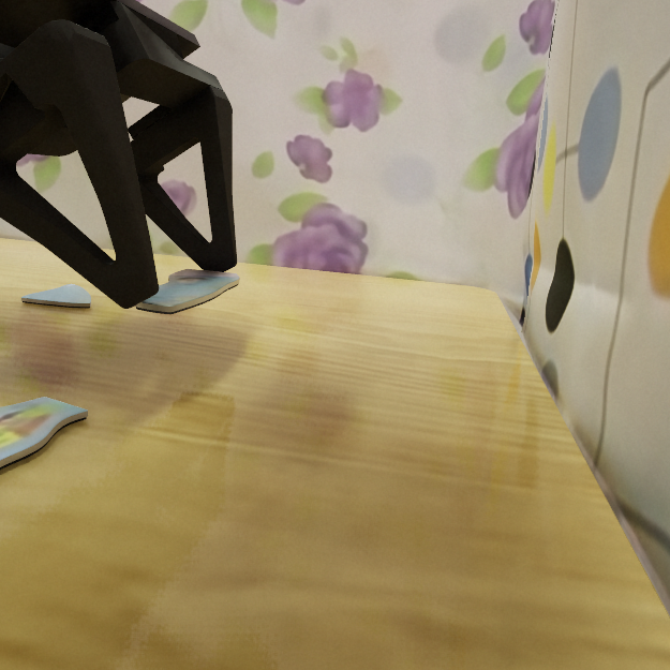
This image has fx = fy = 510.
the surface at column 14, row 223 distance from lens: 0.16 metres
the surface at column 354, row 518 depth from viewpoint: 0.12 metres
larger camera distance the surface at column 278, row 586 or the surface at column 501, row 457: the surface at column 501, row 457
